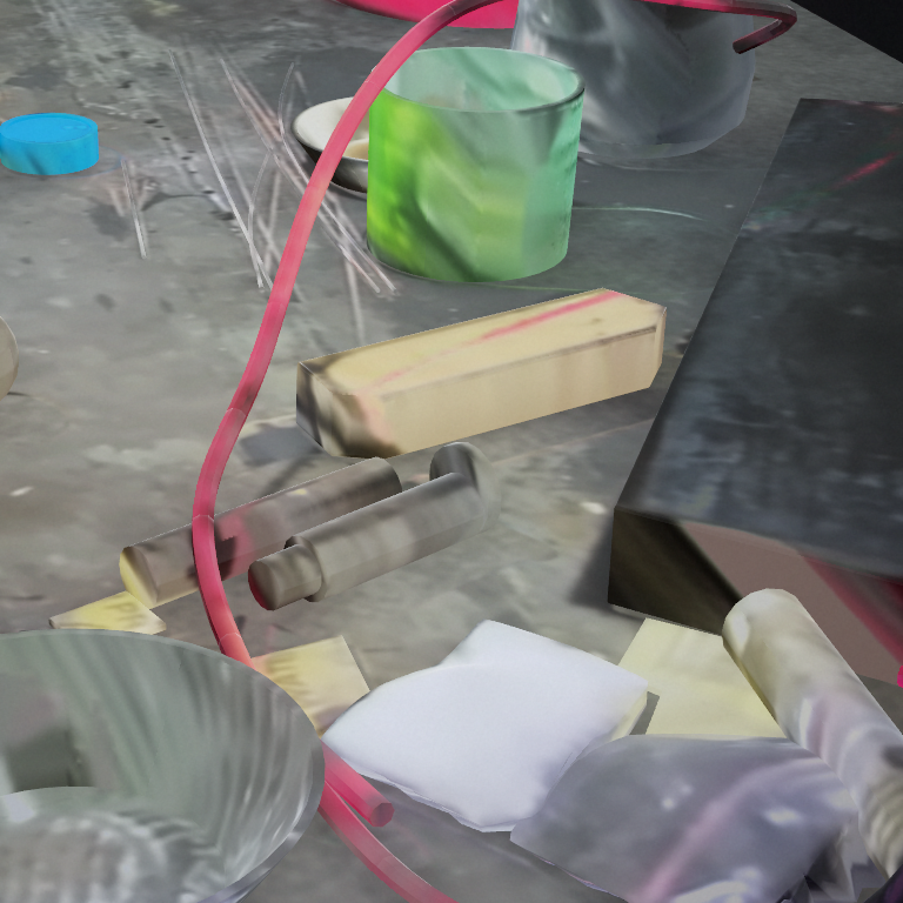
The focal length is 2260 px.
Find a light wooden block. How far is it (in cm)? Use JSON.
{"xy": [373, 421], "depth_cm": 53.2}
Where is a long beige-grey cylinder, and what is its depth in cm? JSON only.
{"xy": [867, 767], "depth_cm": 40.1}
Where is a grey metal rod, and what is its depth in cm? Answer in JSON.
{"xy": [460, 483], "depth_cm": 49.6}
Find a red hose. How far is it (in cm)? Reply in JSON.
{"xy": [218, 600], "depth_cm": 45.4}
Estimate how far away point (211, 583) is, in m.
0.46
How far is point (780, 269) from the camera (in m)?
0.59
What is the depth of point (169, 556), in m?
0.47
